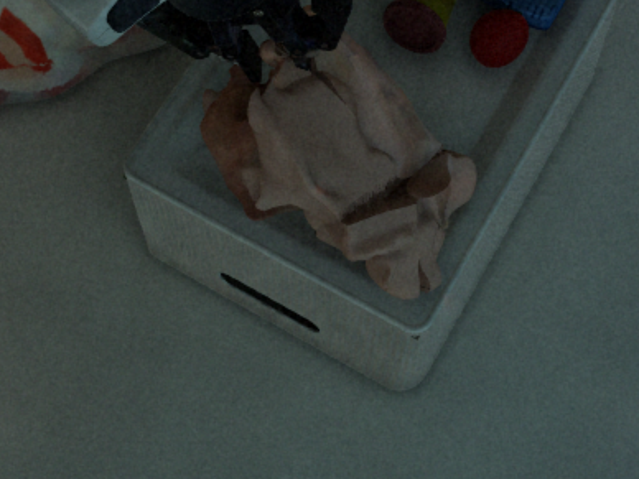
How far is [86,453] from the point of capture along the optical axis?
91.2cm

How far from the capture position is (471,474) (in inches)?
35.39

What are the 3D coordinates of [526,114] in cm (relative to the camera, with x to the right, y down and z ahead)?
(16.0, -9.7, 83.1)

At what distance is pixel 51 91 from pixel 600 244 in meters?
0.523

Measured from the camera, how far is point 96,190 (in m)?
0.991

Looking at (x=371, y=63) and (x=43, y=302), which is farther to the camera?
(x=43, y=302)

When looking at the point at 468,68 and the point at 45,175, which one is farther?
the point at 45,175

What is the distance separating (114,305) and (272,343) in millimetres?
144

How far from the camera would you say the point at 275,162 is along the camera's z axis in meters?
0.693

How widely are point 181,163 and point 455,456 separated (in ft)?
1.099

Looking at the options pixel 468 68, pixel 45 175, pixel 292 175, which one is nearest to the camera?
pixel 292 175

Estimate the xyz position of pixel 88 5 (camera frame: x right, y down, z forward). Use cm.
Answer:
(-11.3, -11.4, 52.8)

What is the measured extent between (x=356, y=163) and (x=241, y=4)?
0.156 m

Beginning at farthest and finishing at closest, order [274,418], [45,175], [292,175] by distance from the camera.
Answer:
[45,175]
[274,418]
[292,175]

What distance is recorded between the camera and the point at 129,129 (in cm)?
101.1

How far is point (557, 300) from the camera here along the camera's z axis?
3.108 feet

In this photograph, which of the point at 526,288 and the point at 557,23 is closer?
the point at 557,23

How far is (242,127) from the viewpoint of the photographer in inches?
27.71

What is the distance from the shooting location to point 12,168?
1.000 m

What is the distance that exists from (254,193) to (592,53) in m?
0.346

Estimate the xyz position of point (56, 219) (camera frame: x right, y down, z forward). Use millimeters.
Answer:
(-238, -18, 982)

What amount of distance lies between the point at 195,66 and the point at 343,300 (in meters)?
0.222

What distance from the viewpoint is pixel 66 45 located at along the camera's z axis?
97.0cm
